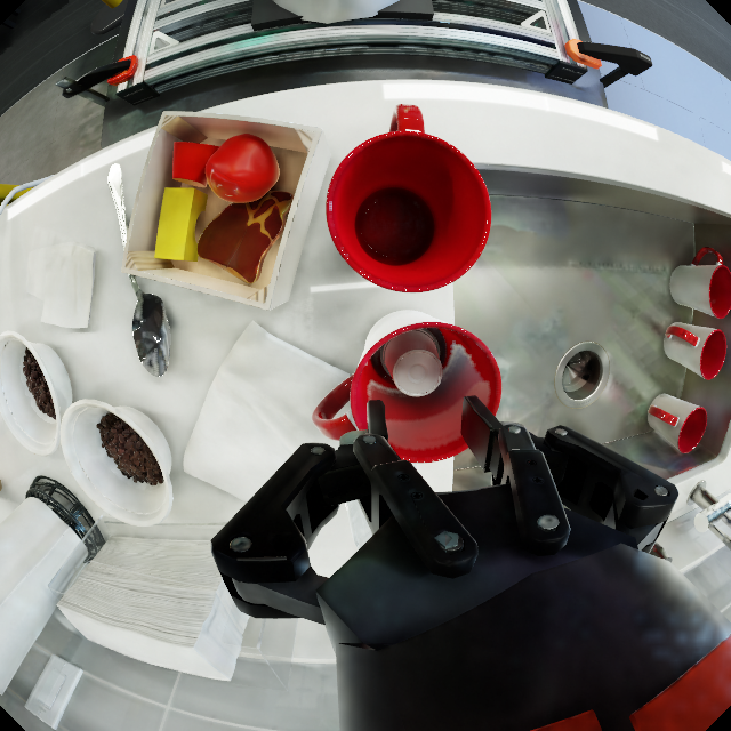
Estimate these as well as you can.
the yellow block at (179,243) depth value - 24 cm
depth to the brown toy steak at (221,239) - 25 cm
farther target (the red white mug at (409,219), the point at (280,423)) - The point at (280,423)
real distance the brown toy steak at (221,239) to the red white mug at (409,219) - 16 cm
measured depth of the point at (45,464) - 34 cm
